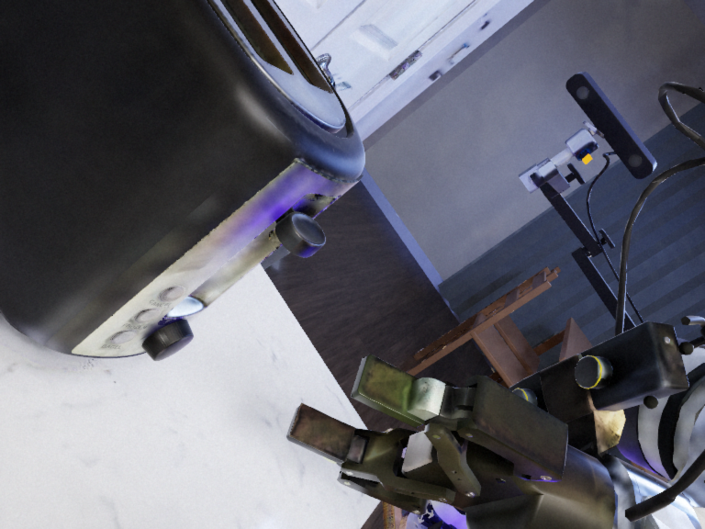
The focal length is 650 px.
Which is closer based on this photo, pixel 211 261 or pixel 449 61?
pixel 211 261

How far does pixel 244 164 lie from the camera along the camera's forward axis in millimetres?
285

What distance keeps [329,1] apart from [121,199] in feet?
2.909

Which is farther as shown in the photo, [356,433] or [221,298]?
[221,298]

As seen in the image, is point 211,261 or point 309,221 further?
point 309,221

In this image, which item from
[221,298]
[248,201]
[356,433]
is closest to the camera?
[248,201]

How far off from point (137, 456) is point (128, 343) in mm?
63

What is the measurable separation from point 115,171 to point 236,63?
7.4cm

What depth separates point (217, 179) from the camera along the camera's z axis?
11.33 inches

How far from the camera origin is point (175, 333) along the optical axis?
0.364 metres

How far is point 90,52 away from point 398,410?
21.3cm

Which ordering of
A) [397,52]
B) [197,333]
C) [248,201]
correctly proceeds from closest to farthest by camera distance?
[248,201] < [197,333] < [397,52]

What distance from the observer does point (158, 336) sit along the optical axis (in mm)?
361

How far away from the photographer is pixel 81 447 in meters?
0.332

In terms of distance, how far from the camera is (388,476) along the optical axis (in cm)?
36.9

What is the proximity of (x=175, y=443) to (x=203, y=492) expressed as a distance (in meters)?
0.034

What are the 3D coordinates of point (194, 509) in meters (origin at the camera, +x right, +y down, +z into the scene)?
(-0.090, 0.140, 0.369)

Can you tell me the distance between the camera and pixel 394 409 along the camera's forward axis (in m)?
0.300

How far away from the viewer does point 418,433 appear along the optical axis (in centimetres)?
36.1

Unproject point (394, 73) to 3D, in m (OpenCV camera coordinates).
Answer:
(0.102, -0.464, 1.574)

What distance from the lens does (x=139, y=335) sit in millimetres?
354

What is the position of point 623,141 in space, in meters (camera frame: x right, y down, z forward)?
(0.371, -0.168, 0.883)

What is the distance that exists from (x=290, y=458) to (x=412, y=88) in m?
1.478
